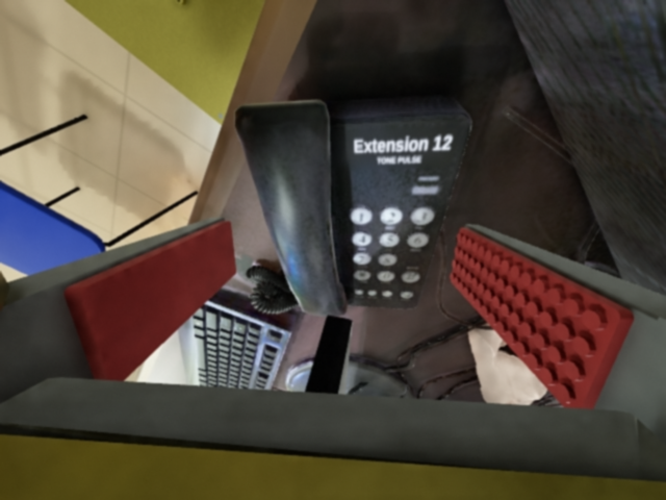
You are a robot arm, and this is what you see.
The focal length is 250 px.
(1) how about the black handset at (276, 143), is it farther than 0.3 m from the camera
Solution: No.
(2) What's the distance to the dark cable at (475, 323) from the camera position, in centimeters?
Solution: 28.8
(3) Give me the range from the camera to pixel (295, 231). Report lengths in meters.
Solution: 0.163
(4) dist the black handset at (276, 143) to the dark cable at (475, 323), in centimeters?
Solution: 28.5
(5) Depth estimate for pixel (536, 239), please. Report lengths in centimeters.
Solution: 22.2
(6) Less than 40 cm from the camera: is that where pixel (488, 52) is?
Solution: Yes.
